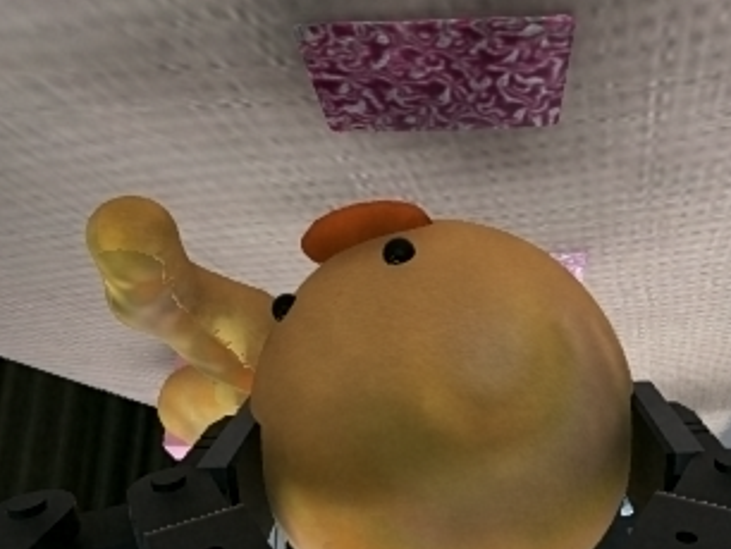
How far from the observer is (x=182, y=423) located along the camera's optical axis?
24.7 cm

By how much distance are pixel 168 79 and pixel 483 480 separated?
0.639 feet

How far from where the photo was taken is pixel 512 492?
11.1cm

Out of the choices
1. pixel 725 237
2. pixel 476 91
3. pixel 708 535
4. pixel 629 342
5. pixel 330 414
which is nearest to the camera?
pixel 708 535

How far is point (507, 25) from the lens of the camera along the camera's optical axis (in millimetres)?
212

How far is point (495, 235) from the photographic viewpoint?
0.140 m

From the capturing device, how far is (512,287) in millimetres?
123

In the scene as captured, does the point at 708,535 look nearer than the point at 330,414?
Yes

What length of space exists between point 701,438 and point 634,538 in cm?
5.4

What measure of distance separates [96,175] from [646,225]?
0.255 meters

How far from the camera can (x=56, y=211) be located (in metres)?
0.350

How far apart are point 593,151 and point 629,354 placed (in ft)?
1.022

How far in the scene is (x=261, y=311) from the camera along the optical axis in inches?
7.31

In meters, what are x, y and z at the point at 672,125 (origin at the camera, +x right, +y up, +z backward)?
(0.119, 0.058, -0.255)

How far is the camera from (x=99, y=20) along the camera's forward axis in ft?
0.752

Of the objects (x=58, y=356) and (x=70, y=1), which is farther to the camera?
(x=58, y=356)

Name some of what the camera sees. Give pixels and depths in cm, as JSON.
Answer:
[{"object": "yellow plush toy", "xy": [443, 433], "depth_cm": 11.0}, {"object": "pink patterned cards", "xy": [404, 65], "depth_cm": 23.4}]

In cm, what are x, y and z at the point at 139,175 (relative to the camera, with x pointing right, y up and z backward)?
(-9.4, 4.1, -31.5)
